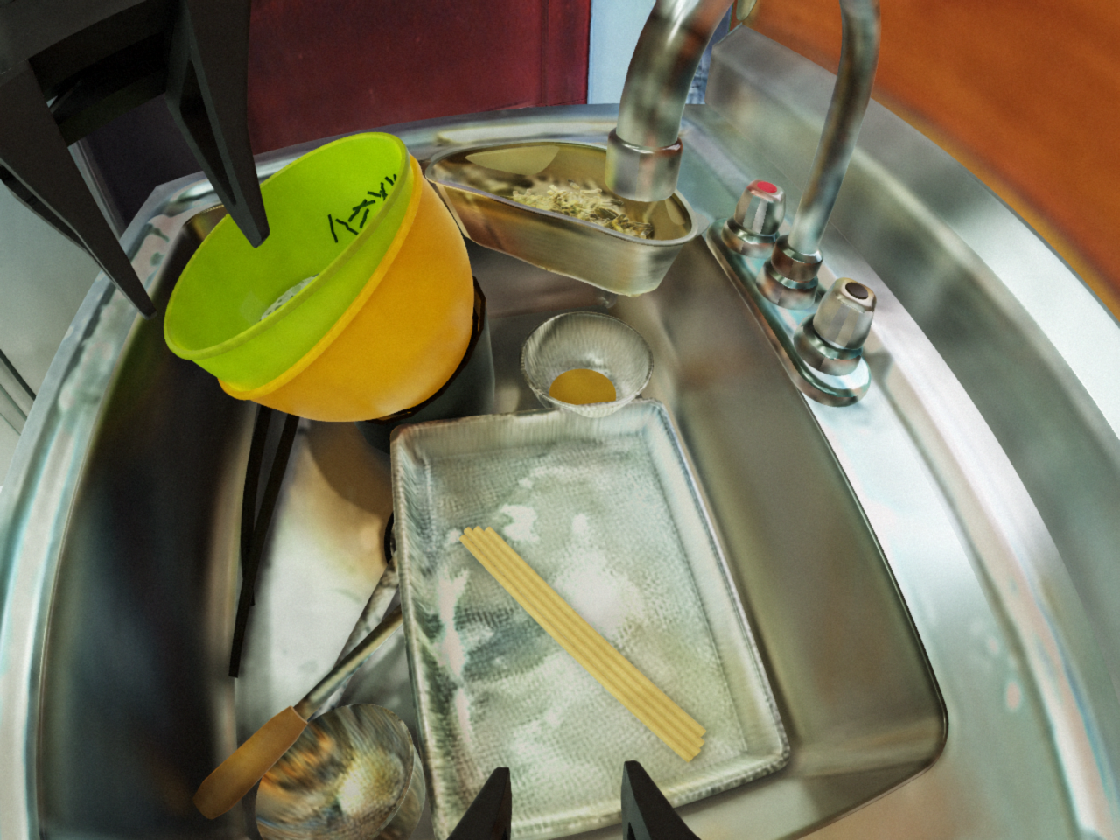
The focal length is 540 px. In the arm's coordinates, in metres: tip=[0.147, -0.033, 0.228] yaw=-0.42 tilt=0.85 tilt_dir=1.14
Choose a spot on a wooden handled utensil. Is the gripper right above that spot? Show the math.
Wooden handled utensil: at (258, 754)
Spot straight below the gripper: (558, 774)
Offset right in the picture ≈ -0.184 m
Offset up in the picture ≈ -0.009 m (as if seen from straight overhead; perspective puts the point's pixel above the landing spot)
Picture right, in the arm's axes = (cos(yaw), sin(yaw)) = (cos(-0.42), sin(-0.42)) = (0.913, -0.408)
Picture up, in the arm's axes = (-sin(yaw), cos(yaw)) = (0.408, 0.913)
Move = offset right · picture right + offset up · picture up = -0.184 · (0.913, -0.408) + (-0.009) · (0.408, 0.913) = (-0.172, 0.067) m
New position = tip + move = (0.147, -0.033) + (-0.172, 0.067) = (-0.025, 0.034) m
Length of the move = √((-0.172)² + 0.067²) = 0.185 m
Lined up (within 0.02 m)? 0.185 ≥ 0.02, so no
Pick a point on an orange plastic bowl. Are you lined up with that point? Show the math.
Orange plastic bowl: at (401, 336)
Spot straight below the gripper: (558, 774)
Offset right in the picture ≈ -0.097 m
Offset up in the picture ≈ 0.237 m
Picture right, in the arm's axes = (cos(yaw), sin(yaw)) = (cos(-0.42), sin(-0.42)) = (0.913, -0.408)
Picture up, in the arm's axes = (-sin(yaw), cos(yaw)) = (0.408, 0.913)
Move = offset right · picture right + offset up · picture up = -0.097 · (0.913, -0.408) + 0.237 · (0.408, 0.913) = (0.008, 0.256) m
New position = tip + move = (0.147, -0.033) + (0.008, 0.256) = (0.155, 0.223) m
Length of the move = √(0.008² + 0.256²) = 0.256 m
Lined up (within 0.02 m)? 0.256 ≥ 0.02, so no
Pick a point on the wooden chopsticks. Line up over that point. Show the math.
Wooden chopsticks: at (633, 696)
Spot straight below the gripper: (558, 774)
Offset right in the picture ≈ 0.050 m
Offset up in the picture ≈ 0.051 m
Picture right, in the arm's axes = (cos(yaw), sin(yaw)) = (cos(-0.42), sin(-0.42)) = (0.913, -0.408)
Picture up, in the arm's axes = (-sin(yaw), cos(yaw)) = (0.408, 0.913)
Move = offset right · picture right + offset up · picture up = 0.050 · (0.913, -0.408) + 0.051 · (0.408, 0.913) = (0.066, 0.026) m
New position = tip + move = (0.147, -0.033) + (0.066, 0.026) = (0.213, -0.007) m
Length of the move = √(0.066² + 0.026²) = 0.071 m
Lined up to begin with (within 0.02 m)? 0.071 ≥ 0.02, so no
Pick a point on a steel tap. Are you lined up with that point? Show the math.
Steel tap: at (833, 374)
Spot straight below the gripper: (558, 774)
Offset right in the picture ≈ 0.141 m
Offset up in the picture ≈ 0.173 m
Picture right, in the arm's axes = (cos(yaw), sin(yaw)) = (cos(-0.42), sin(-0.42)) = (0.913, -0.408)
Picture up, in the arm's axes = (-sin(yaw), cos(yaw)) = (0.408, 0.913)
Move = offset right · picture right + offset up · picture up = 0.141 · (0.913, -0.408) + 0.173 · (0.408, 0.913) = (0.199, 0.100) m
New position = tip + move = (0.147, -0.033) + (0.199, 0.100) = (0.346, 0.067) m
Length of the move = √(0.199² + 0.100²) = 0.223 m
Lined up (within 0.02 m)? 0.223 ≥ 0.02, so no
